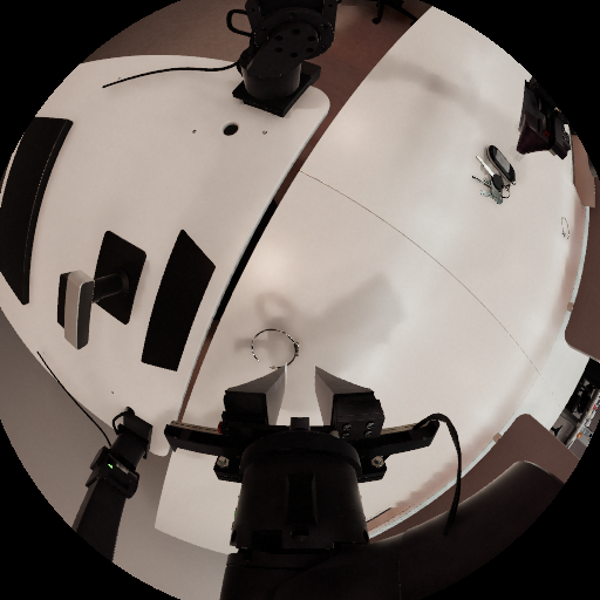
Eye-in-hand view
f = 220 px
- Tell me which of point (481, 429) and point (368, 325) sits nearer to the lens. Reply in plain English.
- It looks like point (368, 325) is nearer.
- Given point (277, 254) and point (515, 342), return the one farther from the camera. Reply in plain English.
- My answer is point (515, 342).
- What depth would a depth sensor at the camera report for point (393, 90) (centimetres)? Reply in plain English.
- Maybe 18.5 cm.
